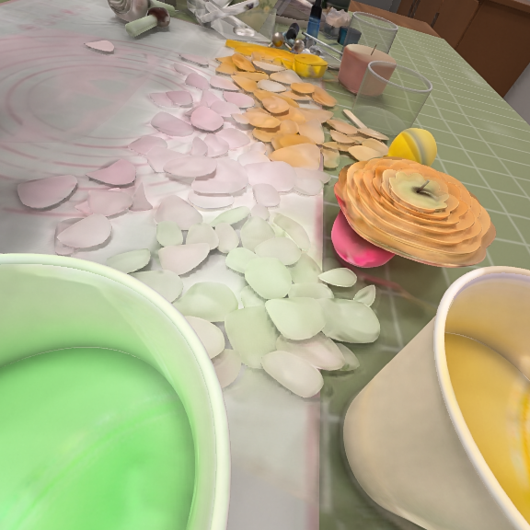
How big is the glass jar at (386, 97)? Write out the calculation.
True size ≈ 7.4 cm
Edges: (359, 85), (419, 111)
Apparent size = √((419 − 359)² + (111 − 85)²) = 65 px
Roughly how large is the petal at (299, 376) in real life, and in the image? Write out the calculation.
True size ≈ 3.0 cm
Edges: (267, 353), (319, 390)
Apparent size = √((319 − 267)² + (390 − 353)²) = 64 px
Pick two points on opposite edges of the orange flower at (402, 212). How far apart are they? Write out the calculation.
True size ≈ 9.6 cm
Edges: (339, 212), (486, 212)
Apparent size = 486 − 339 = 147 px
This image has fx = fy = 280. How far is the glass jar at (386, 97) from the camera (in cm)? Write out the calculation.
Distance = focal length × true size / apparent size = 280 × 7.4 / 65 = 31.9 cm
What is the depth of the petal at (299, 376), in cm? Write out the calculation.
Distance = focal length × true size / apparent size = 280 × 3.0 / 64 = 13.1 cm
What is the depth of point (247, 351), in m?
0.144
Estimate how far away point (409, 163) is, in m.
0.204
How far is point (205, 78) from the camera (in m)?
0.322
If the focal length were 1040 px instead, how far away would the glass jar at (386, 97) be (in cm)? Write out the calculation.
Distance = focal length × true size / apparent size = 1040 × 7.4 / 65 = 118.4 cm
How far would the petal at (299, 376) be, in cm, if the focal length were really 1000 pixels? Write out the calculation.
Distance = focal length × true size / apparent size = 1000 × 3.0 / 64 = 46.9 cm
